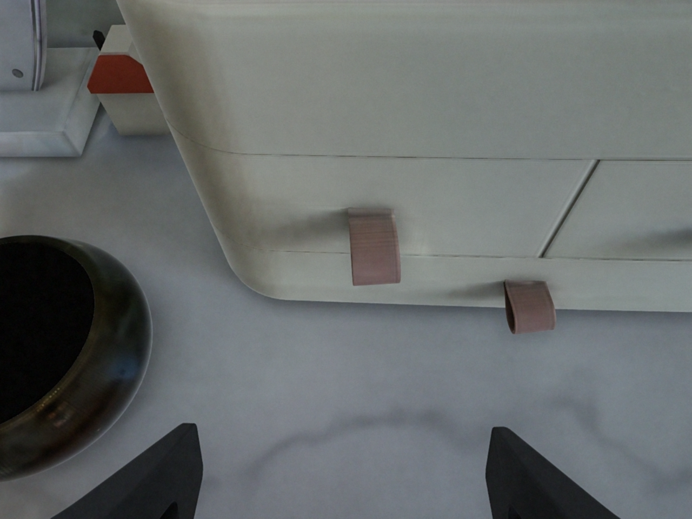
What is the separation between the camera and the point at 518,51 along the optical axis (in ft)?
0.357

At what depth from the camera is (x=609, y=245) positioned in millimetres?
171

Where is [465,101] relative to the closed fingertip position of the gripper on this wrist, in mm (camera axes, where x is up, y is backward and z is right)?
(78, -17, 30)

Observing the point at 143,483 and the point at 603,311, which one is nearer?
the point at 143,483

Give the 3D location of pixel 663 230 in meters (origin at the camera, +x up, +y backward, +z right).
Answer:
(0.009, -0.162, 0.104)

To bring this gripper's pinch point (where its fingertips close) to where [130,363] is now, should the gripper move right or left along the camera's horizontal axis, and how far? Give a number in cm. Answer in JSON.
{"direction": "left", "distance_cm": 8.0}

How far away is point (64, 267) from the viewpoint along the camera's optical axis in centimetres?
19.1

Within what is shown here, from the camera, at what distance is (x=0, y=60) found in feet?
0.894

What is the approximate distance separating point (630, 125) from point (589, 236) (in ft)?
0.165

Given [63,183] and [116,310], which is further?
[63,183]

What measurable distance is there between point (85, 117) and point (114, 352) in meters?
0.178

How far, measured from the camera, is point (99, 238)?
25.8 cm

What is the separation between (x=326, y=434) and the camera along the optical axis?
20.4 cm

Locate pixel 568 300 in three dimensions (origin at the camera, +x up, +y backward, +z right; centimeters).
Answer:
(-1.7, -20.7, 9.3)

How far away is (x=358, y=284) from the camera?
0.503 feet

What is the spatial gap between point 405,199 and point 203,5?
0.078 metres

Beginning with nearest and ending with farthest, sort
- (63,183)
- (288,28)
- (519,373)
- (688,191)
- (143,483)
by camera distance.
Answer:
(143,483) < (288,28) < (688,191) < (519,373) < (63,183)

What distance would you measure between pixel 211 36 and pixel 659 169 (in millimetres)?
123

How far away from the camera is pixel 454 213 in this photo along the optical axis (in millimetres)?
160

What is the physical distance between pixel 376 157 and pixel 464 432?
0.124 metres

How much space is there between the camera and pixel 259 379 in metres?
0.217

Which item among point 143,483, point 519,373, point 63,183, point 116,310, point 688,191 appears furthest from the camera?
point 63,183

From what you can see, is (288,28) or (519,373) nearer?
(288,28)

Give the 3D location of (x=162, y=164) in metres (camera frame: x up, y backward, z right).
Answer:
(0.055, -0.284, -0.105)

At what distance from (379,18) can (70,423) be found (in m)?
0.161

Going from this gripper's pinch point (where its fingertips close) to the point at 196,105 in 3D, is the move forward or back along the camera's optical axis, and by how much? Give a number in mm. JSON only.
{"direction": "forward", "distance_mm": 25}

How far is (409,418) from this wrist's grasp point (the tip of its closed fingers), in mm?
108
